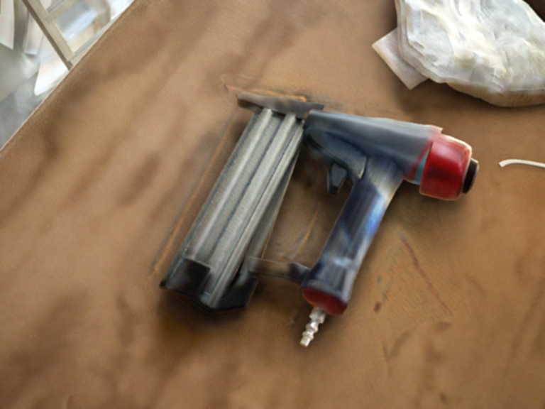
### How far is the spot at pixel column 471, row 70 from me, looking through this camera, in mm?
623

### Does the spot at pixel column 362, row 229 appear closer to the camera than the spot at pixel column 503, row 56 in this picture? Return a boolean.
True

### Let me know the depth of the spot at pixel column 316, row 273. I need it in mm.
535

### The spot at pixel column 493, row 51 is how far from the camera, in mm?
646

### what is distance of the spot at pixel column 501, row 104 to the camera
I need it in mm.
642

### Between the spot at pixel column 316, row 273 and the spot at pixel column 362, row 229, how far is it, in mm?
57

